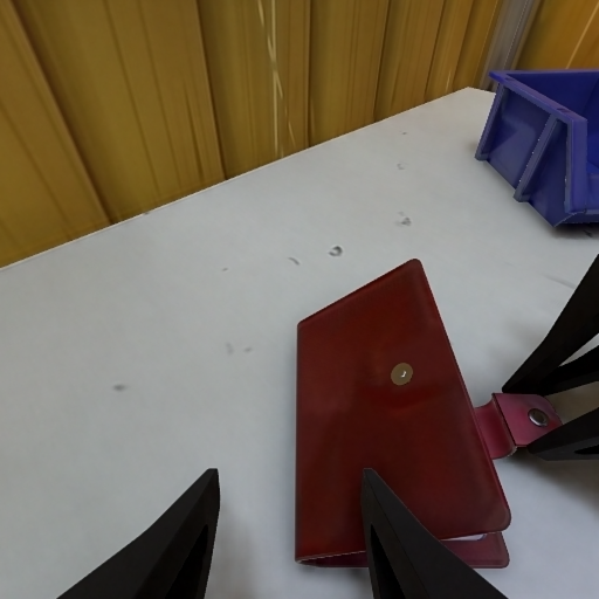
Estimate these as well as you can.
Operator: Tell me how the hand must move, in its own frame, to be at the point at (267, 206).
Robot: 2.6 cm to the left, 6.9 cm up, 24.5 cm forward
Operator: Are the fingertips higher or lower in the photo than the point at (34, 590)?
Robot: higher
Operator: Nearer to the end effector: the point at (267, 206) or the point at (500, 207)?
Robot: the point at (267, 206)
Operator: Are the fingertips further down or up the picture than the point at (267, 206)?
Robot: down
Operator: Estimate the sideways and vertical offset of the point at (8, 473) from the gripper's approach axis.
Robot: 12.9 cm to the left, 3.5 cm down
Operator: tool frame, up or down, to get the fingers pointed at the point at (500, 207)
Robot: up
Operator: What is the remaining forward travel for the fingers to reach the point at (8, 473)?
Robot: about 4.0 cm
